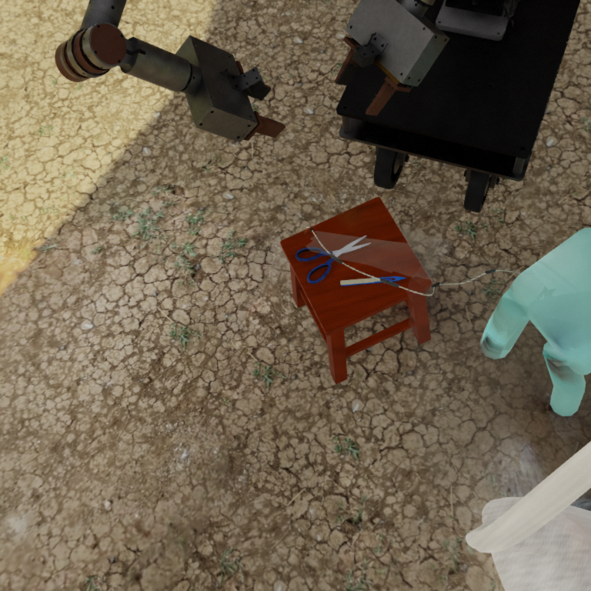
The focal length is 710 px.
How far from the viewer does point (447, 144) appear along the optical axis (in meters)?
1.737

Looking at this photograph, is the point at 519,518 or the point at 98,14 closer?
the point at 519,518

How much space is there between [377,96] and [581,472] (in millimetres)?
776

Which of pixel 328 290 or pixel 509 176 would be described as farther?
pixel 509 176

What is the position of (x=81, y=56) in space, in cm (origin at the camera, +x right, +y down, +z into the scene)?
(-27.7, -31.0, 91.5)

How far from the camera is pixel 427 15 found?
5.913 ft

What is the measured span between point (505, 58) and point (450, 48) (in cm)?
13.7

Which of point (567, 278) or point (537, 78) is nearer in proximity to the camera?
point (567, 278)

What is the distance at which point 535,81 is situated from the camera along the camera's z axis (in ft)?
5.487

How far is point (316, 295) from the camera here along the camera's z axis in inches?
61.78

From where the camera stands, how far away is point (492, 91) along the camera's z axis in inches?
65.99

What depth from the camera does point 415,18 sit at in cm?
101.4

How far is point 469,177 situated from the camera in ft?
6.190

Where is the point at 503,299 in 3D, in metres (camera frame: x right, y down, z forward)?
(0.458, 0.009, 1.554)

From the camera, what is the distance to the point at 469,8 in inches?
67.94

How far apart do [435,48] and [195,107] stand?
358 millimetres

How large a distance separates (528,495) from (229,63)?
0.776 m
